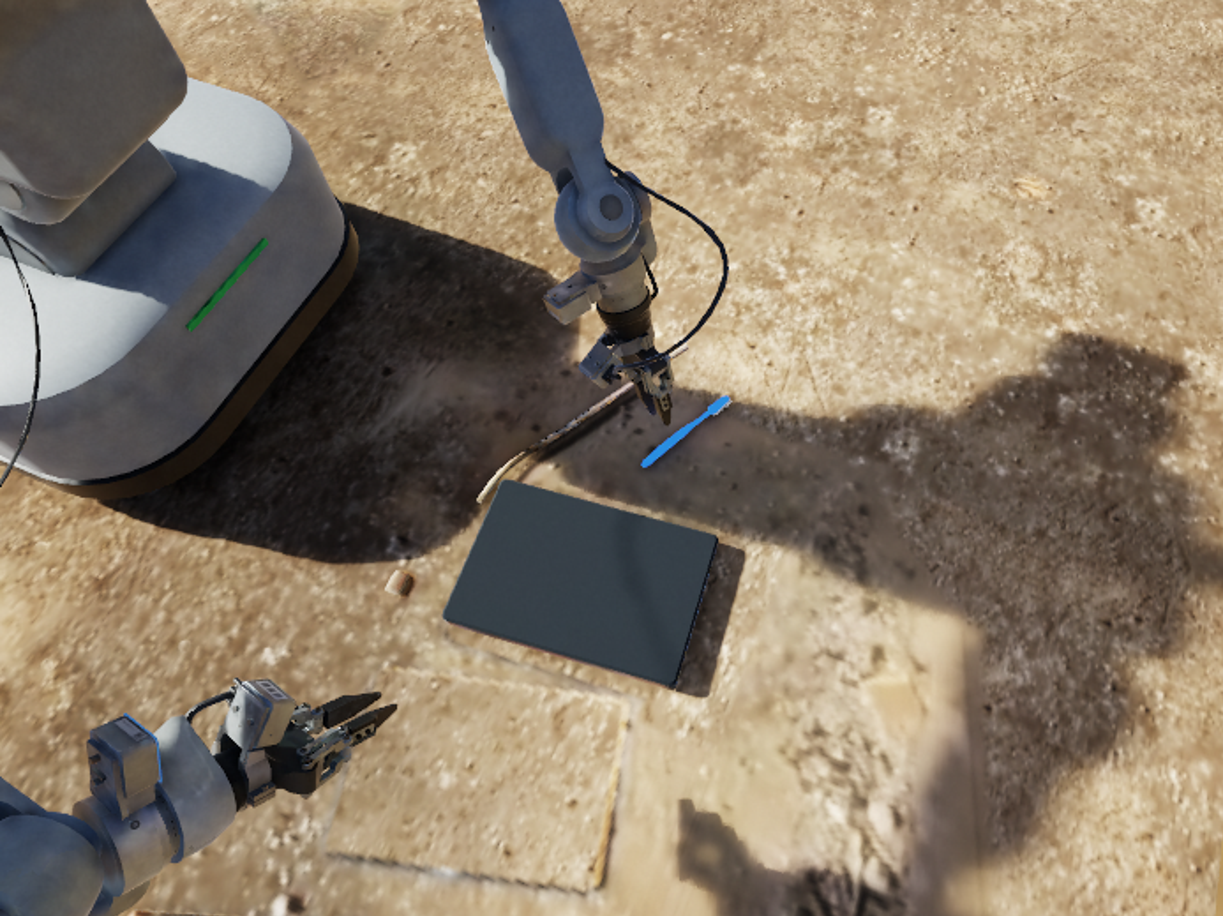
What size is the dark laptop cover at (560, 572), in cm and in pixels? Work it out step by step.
Real size: about 31.1 cm
Endpoints: (471, 546), (696, 612)
Apparent size = sqrt((696 - 471)^2 + (612 - 546)^2) = 234 px
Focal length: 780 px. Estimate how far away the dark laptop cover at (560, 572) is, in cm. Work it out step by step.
Depth = focal length * real size / apparent size = 780 * 31.1 / 234 = 103.7 cm
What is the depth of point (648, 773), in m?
0.939
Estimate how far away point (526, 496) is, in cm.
107.0
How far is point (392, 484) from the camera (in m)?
1.108
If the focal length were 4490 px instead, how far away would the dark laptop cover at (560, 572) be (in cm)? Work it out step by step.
Depth = focal length * real size / apparent size = 4490 * 31.1 / 234 = 596.7 cm
